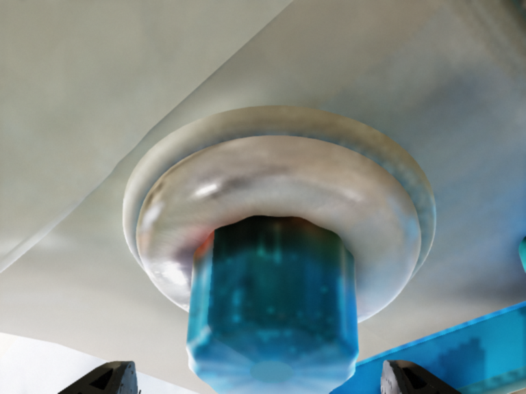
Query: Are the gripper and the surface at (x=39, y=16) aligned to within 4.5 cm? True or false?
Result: False.
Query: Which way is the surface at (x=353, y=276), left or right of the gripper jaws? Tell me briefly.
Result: Measured against the claw, the surface at (x=353, y=276) lies right.
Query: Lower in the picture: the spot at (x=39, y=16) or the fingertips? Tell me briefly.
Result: In the picture, the fingertips appear lower than the spot at (x=39, y=16).
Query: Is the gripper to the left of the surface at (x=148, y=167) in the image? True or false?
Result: False.
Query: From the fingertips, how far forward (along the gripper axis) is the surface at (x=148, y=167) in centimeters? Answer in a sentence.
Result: Depth-wise, along the approach, the surface at (x=148, y=167) lies in front of the fingers by 2.7 cm.
